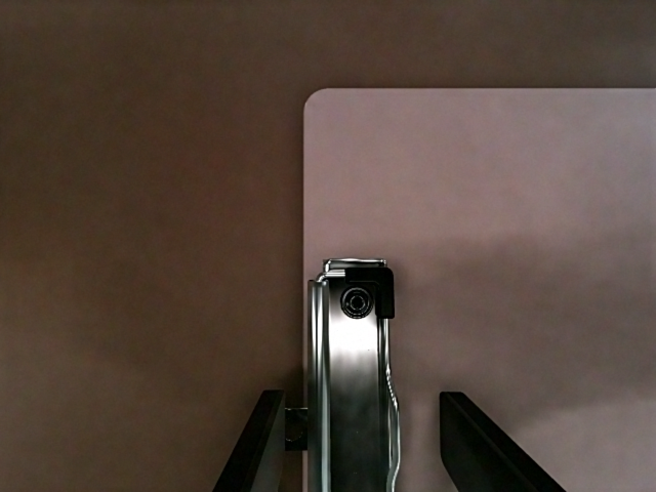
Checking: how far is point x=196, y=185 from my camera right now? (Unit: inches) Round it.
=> 3 in, roughly.
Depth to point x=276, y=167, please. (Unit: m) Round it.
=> Roughly 0.07 m from the viewpoint.
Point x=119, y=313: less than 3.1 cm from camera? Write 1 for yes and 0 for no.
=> 0
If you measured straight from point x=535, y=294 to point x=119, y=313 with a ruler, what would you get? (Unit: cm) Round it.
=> I get 14 cm.
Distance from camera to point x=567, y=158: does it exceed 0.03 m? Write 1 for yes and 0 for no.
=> 1
